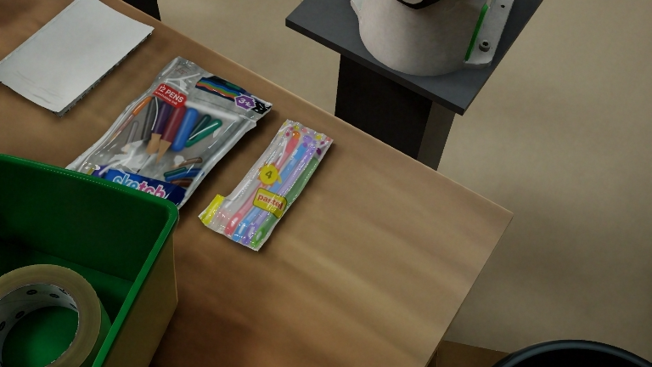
Query: Please verify whether the lens is less than 60 inches from the large pen pack located at [182, 125].
[1] Yes
[2] No
Result: [1]
Query: Please verify whether the lens is less than 40 inches from the small pastel pen pack located at [293, 154].
[1] No
[2] Yes
Result: [2]
Query: Please verify whether the lens is less than 33 inches from pixel [607, 186].
[1] Yes
[2] No
Result: [2]
Query: Please verify whether the lens is less than 10 inches from pixel [244, 360].
[1] No
[2] Yes
Result: [1]
